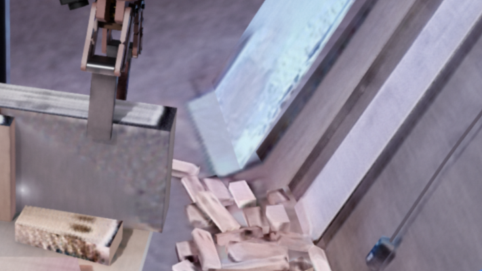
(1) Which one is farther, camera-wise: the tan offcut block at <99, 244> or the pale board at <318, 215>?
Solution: the pale board
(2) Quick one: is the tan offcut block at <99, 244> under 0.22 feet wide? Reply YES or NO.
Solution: YES
